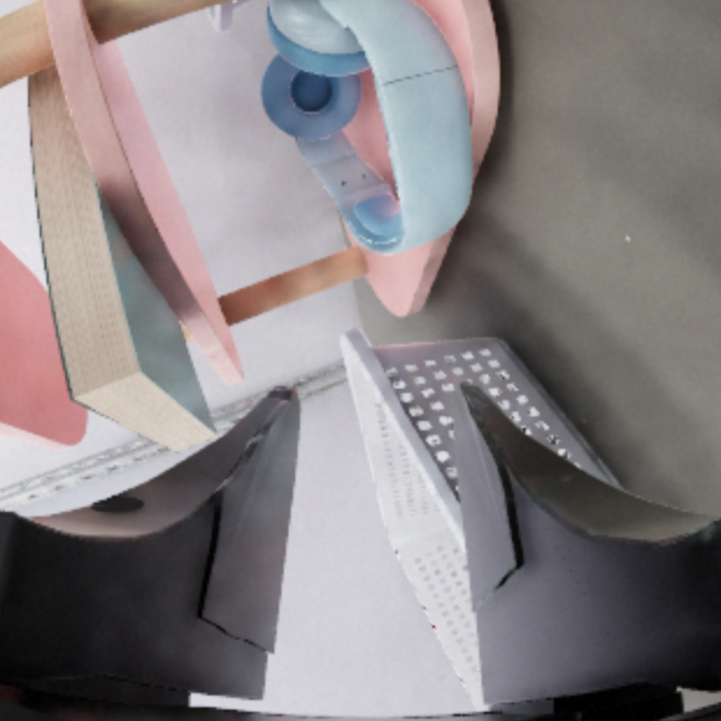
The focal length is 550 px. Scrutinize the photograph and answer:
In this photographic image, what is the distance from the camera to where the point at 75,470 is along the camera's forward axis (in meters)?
0.781

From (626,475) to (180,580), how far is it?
272 mm

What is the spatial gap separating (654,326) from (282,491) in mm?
173

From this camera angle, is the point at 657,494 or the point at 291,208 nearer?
the point at 657,494

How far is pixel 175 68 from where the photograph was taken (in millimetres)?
498

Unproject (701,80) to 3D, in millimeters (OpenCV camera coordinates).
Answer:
(109, -87, 135)

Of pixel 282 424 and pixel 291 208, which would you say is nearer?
pixel 282 424

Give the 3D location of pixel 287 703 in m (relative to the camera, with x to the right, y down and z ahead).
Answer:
(-0.082, 0.400, 0.551)

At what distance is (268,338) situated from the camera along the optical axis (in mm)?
789

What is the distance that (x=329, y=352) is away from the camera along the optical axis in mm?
854

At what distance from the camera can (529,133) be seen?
0.241m

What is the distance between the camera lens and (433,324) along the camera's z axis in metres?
0.503

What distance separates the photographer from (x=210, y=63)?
0.510 m

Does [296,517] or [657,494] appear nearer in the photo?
[657,494]

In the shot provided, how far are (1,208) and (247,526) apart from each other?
601 millimetres

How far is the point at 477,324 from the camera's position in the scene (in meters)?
0.403

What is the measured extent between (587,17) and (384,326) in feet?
1.764
